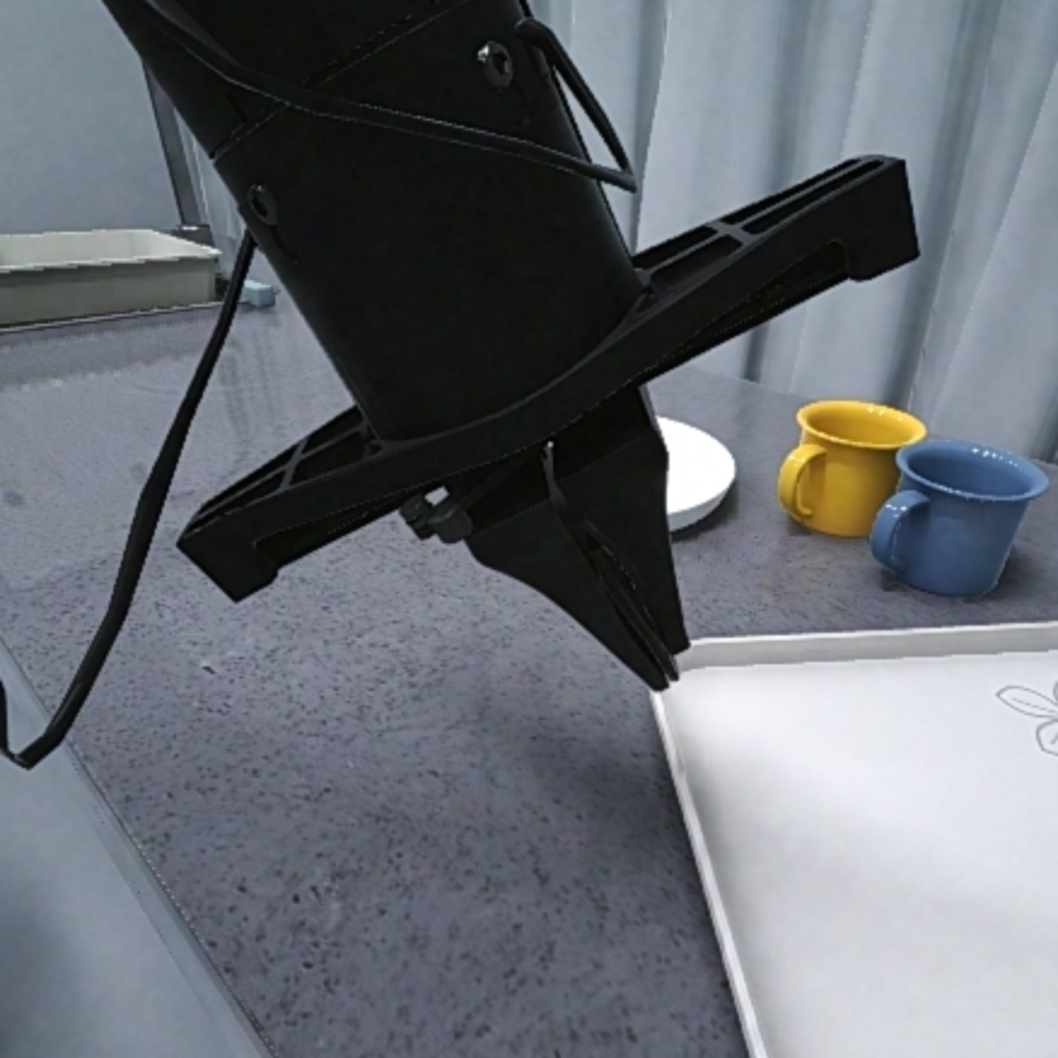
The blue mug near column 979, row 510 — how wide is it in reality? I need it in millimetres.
69 mm
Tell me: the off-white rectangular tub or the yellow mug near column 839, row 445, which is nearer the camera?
the yellow mug
